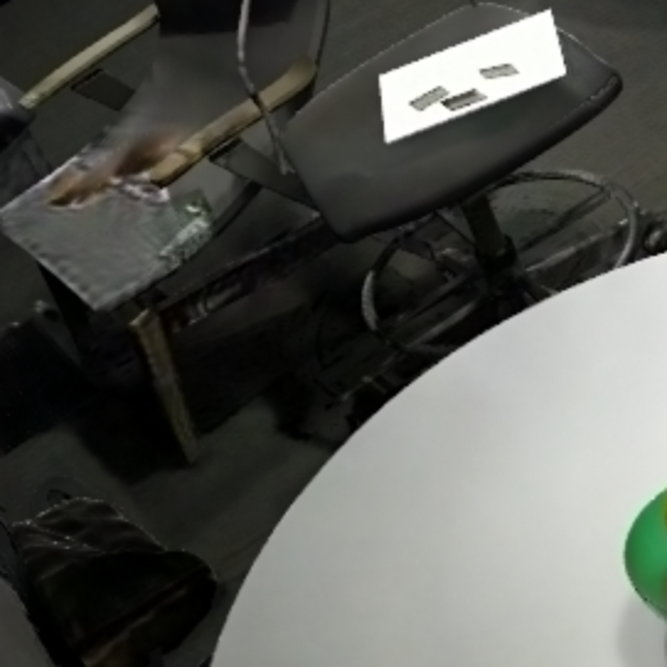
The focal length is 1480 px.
which is deeper point (x=633, y=459) or the office chair located at (x=363, y=171) The office chair located at (x=363, y=171).
distance from camera to the card located at (x=481, y=84)? A rough figure will do. ~232 cm.
Give me the depth of the armchair located at (x=175, y=200). A rough figure will do. ~294 cm.
420 cm — is point (x=547, y=107) closer than that to the camera? Yes.
From this vantage point, how far off is point (x=38, y=540)? A rough figure will do. ~266 cm.
Give the 3D distance separating the office chair located at (x=363, y=171) and the armchair located at (x=175, y=200). A rough figure will do. ~75 cm.
Is it the case that point (x=466, y=183) is closer to the camera than point (x=276, y=631)? No.
I'm wondering how far point (x=633, y=459) is from the card located at (x=481, y=84). A rough figure will do. ~107 cm.
